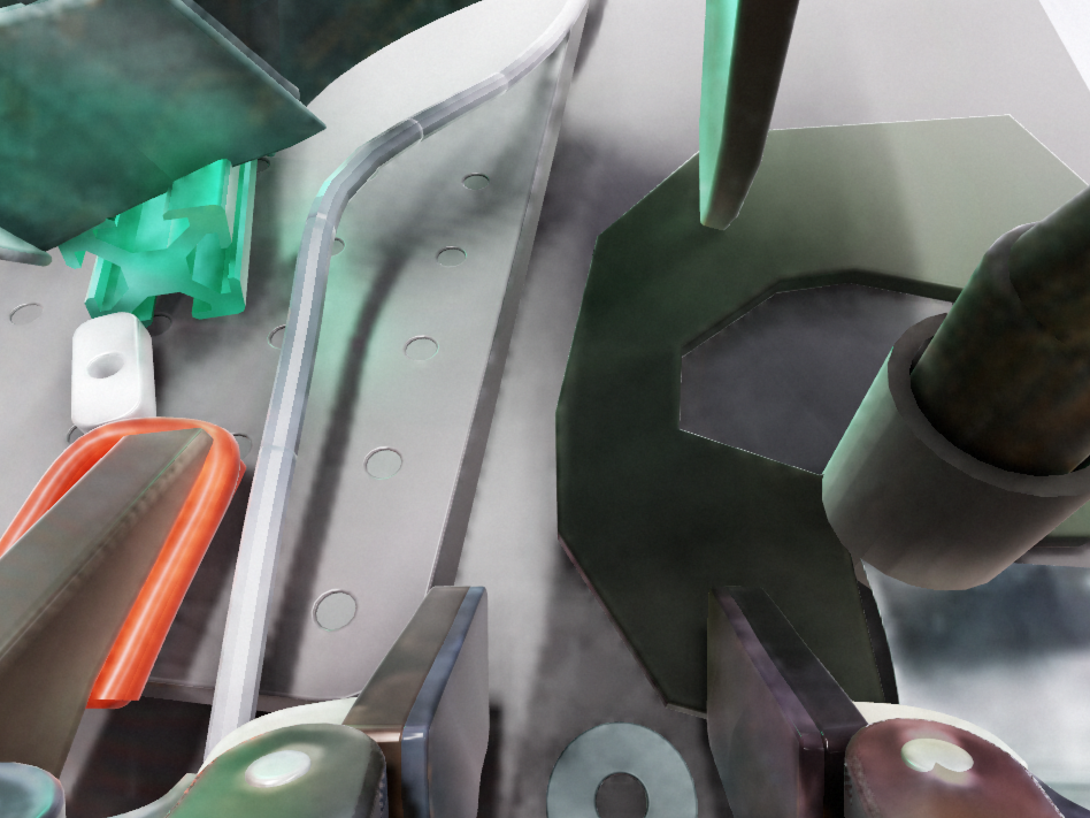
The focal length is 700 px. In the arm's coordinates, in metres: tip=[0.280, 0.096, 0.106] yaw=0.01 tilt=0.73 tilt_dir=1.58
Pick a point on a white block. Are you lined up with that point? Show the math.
White block: at (110, 350)
Going straight down, the gripper lands at: (590, 693)
Gap right in the image ≈ -0.082 m
Gap up in the image ≈ 0.053 m
Image right, in the arm's axes = (cos(yaw), sin(yaw)) = (cos(0.01), sin(0.01)) = (1.000, 0.010)
Image up, in the arm's axes = (-sin(yaw), cos(yaw)) = (-0.010, 1.000)
Move = gap right · image right + gap up · image up = -0.082 · (1.000, 0.010) + 0.053 · (-0.010, 1.000) = (-0.083, 0.052) m
New position = tip + move = (0.280, 0.096) + (-0.083, 0.052) = (0.197, 0.148) m
Length of the move = √((-0.083)² + 0.052²) = 0.098 m
Lined up (within 0.02 m)? 0.098 ≥ 0.02, so no
